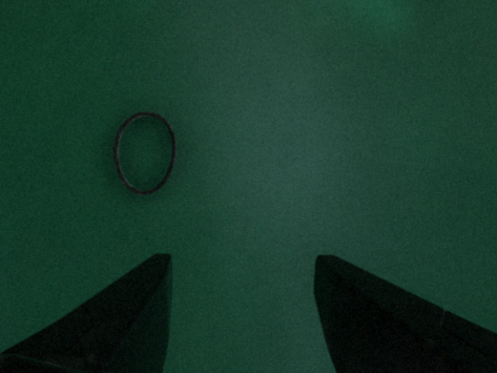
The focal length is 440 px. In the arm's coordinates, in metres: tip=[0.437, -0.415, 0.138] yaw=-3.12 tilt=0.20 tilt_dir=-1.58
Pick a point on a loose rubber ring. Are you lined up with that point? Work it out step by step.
Loose rubber ring: at (174, 143)
Spot straight below the gripper: (229, 228)
Error right in the image ~ -0.020 m
Error up in the image ~ 0.031 m
Image right, in the arm's axes = (cos(yaw), sin(yaw)) = (cos(-3.12), sin(-3.12)) = (-1.000, -0.022)
Image up, in the arm's axes = (-sin(yaw), cos(yaw)) = (0.022, -1.000)
Move = error right * image right + error up * image up = -0.020 * (-1.000, -0.022) + 0.031 * (0.022, -1.000) = (0.021, -0.031) m
Goal = tip + move = (0.437, -0.415) + (0.021, -0.031) = (0.458, -0.446) m
Distance to move = sqrt(0.021**2 + (-0.031)**2) = 0.037 m
Lined up (within 0.02 m)? 0.037 >= 0.02, so no
